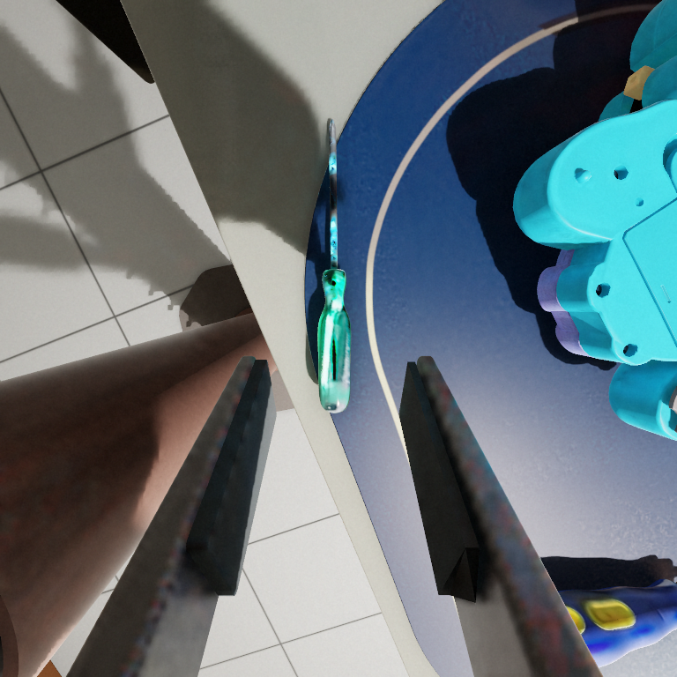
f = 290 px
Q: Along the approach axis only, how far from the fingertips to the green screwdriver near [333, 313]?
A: Estimated 5.3 cm.
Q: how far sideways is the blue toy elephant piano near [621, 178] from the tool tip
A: Around 9.3 cm right.
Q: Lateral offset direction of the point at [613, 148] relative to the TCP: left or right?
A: The answer is right.
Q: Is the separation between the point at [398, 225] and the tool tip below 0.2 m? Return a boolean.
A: True
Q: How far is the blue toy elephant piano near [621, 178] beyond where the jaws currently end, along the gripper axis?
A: Looks like 4.9 cm.
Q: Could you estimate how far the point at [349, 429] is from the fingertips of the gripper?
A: I'd put it at 7.9 cm.
